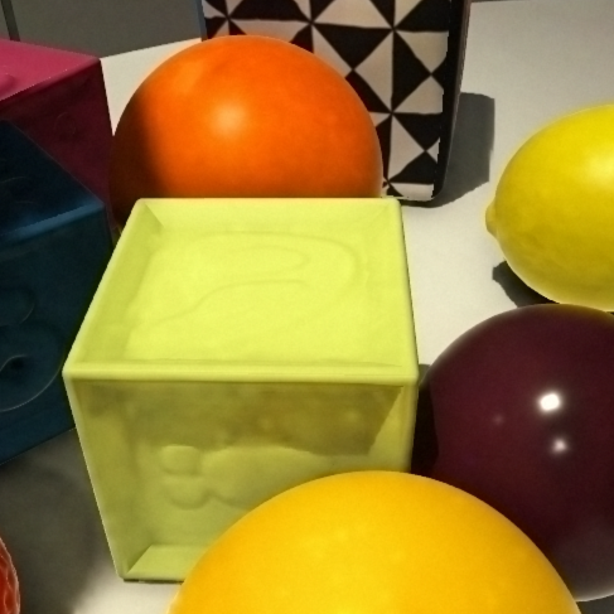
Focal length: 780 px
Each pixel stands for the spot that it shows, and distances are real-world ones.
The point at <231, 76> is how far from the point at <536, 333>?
91 mm.
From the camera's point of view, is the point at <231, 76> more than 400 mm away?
Nope.
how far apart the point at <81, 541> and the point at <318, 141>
99 mm.
